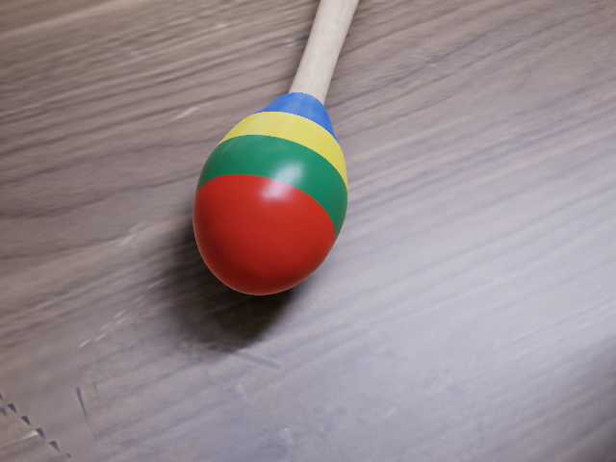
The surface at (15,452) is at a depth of 39.8 centimetres.
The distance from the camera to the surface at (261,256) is 38.7 centimetres.
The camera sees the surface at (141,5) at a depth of 48.3 centimetres.
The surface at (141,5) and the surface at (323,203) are 14.8 centimetres apart.
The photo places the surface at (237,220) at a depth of 38.6 centimetres.
